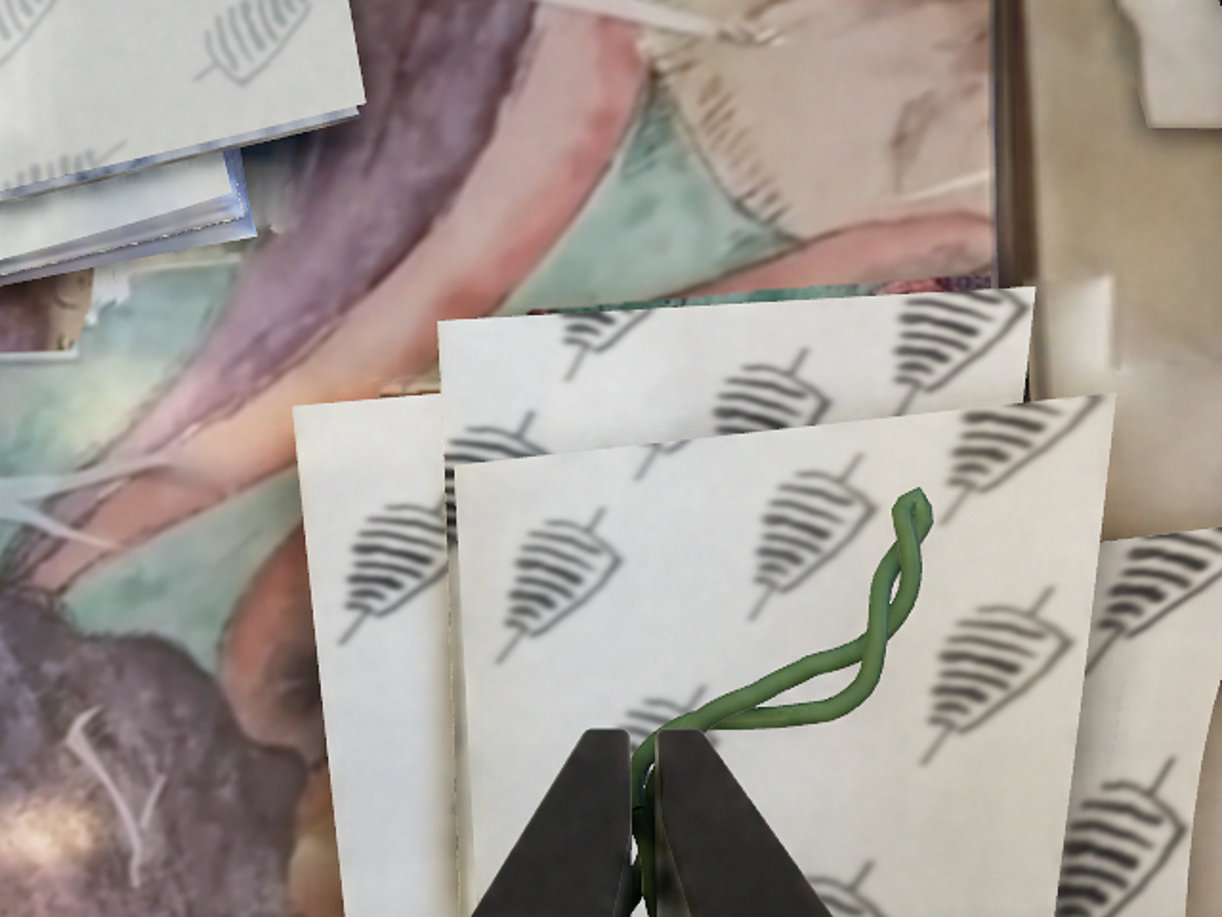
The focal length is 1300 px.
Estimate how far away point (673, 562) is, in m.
0.220
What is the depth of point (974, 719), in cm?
20.6
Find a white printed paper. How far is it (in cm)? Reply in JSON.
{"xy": [405, 824], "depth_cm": 22.3}
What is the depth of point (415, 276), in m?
0.256
